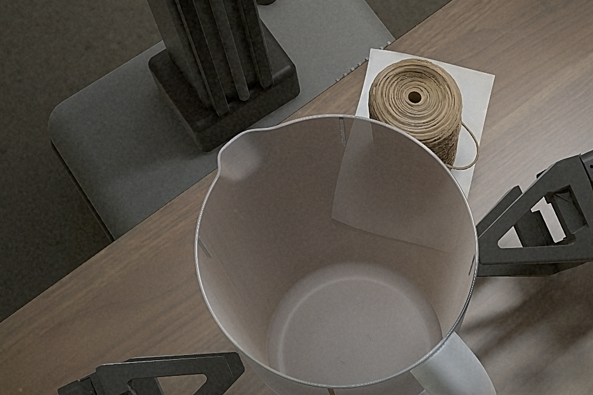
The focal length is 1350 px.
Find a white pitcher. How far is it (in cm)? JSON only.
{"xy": [347, 273], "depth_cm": 103.1}
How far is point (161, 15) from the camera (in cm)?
158.2
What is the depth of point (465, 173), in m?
1.06
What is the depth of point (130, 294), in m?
1.03
